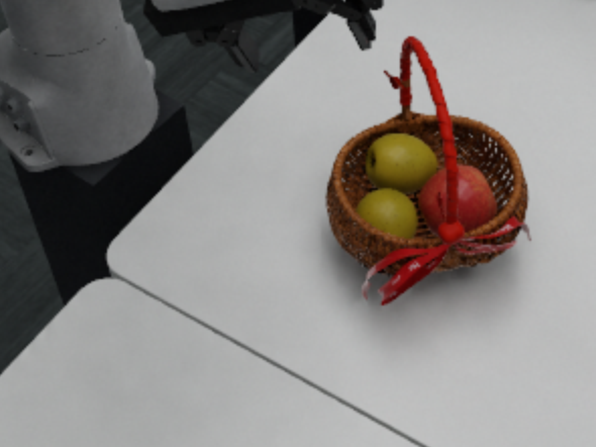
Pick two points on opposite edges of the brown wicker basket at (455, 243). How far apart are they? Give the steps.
True size ~ 18.2 cm
Opposite edges: (333, 236), (487, 125)
Size in the image = sqrt((487 - 333)**2 + (236 - 125)**2) = 190 px
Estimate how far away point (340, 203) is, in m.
0.970
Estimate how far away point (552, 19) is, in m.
1.283
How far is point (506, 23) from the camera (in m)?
1.280
